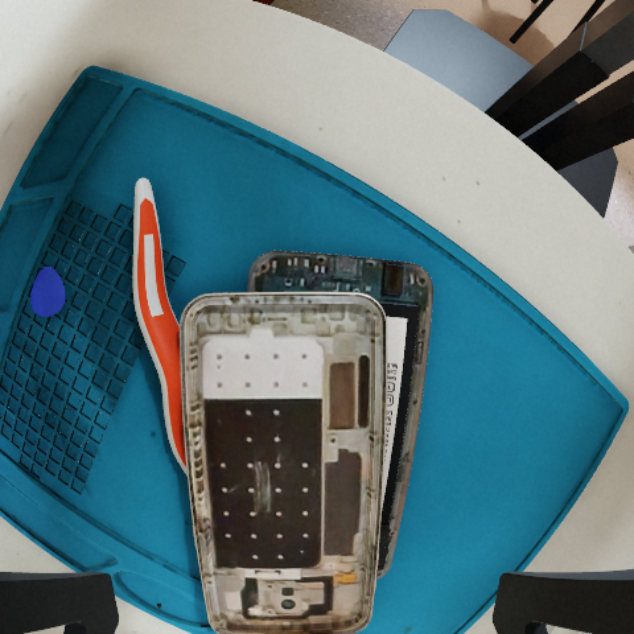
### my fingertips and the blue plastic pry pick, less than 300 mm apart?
yep

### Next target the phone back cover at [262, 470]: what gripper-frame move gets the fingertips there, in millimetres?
Move 16 mm left, 21 mm up and 62 mm forward.

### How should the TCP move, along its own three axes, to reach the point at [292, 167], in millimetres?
5 mm left, 133 mm up and 49 mm forward.

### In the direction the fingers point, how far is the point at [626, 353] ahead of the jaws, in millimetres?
About 72 mm, forward only.

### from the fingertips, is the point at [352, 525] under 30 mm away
nope

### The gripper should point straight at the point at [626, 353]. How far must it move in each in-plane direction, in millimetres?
That's 170 mm right and 66 mm up.

